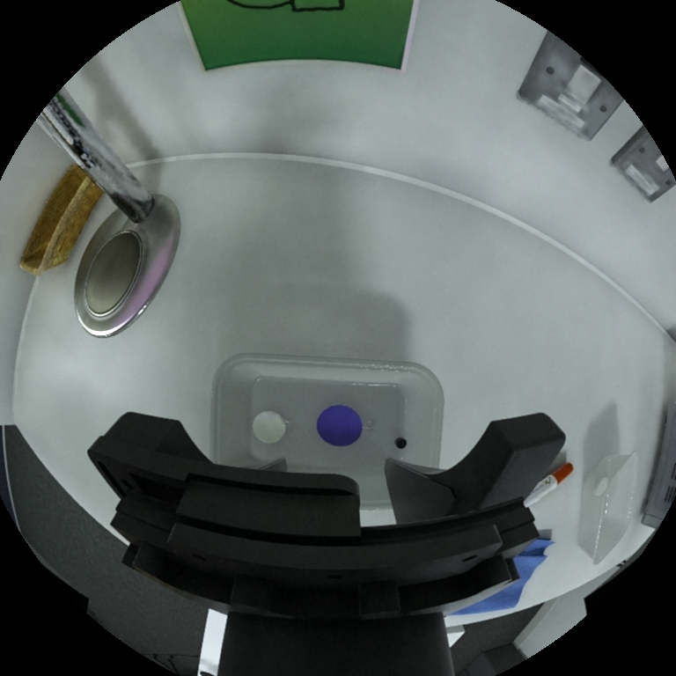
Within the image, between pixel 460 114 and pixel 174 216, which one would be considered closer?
pixel 460 114

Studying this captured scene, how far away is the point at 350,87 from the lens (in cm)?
16.1

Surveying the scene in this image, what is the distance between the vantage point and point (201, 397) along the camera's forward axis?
22.5 cm

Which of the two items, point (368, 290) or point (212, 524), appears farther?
point (368, 290)

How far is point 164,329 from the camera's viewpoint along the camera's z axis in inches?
9.29

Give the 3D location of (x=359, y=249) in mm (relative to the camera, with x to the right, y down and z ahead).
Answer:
(22, -90, 251)

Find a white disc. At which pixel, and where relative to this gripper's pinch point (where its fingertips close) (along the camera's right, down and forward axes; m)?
(262, 425), offset (-0.065, -0.001, 0.065)

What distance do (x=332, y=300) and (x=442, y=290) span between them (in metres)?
0.113

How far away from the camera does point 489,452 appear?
48 mm

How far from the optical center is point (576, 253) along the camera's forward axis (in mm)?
254

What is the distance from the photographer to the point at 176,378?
22.7 centimetres

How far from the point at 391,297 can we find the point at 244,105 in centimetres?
27.9

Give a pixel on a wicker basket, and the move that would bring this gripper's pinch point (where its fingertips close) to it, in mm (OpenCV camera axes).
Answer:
(84, 202), offset (-435, -312, 94)

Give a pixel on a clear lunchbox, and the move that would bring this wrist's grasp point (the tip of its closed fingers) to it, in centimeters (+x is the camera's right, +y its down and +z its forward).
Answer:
(595,473), offset (36.1, 11.1, 4.3)

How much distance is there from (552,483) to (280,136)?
525 mm

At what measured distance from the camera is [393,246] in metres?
0.253

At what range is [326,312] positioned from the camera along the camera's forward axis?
0.240m

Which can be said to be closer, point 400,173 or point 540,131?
point 540,131

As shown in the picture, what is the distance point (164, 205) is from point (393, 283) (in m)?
0.318

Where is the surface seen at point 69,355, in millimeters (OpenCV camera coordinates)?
(-393, 25, 229)
